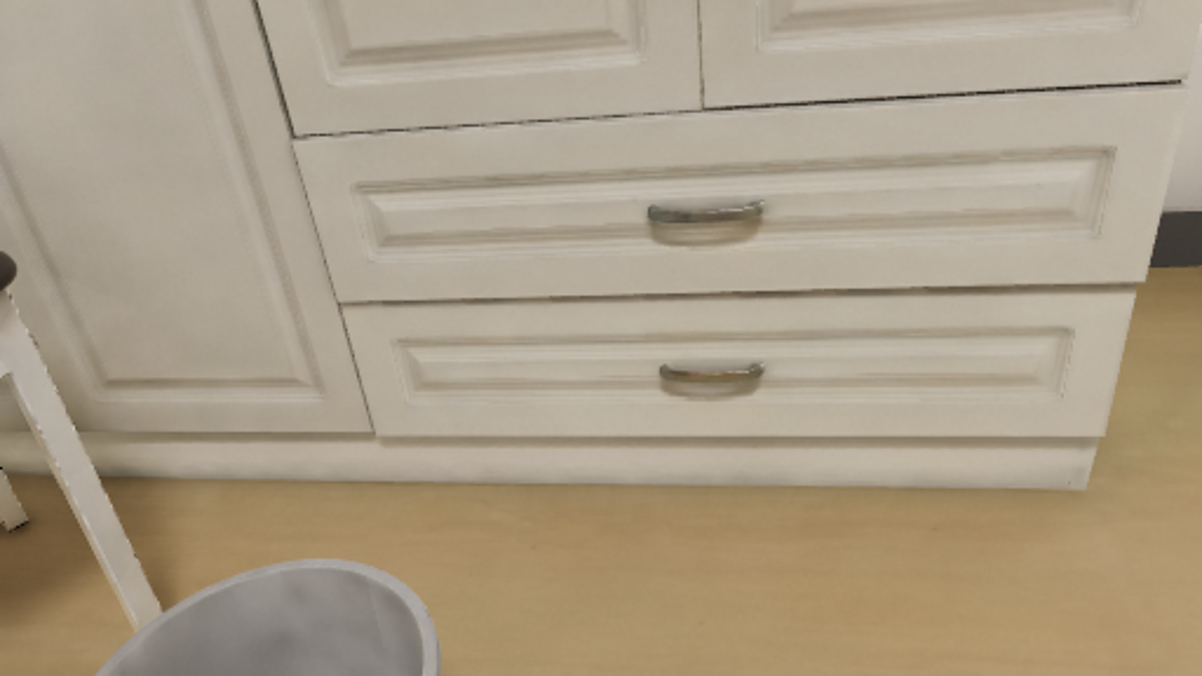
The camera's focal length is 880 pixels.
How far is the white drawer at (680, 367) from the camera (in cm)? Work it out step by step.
Actual size ≈ 79.1 cm
Edge pixels: (359, 375), (1121, 358)
Apparent size = sqrt((1121 - 359)^2 + (375 - 358)^2) = 762 px
Depth = focal length * actual size / apparent size = 880 * 79.1 / 762 = 91.3 cm
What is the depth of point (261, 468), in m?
1.118
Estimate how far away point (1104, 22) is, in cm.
71.4
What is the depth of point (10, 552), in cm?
105.4
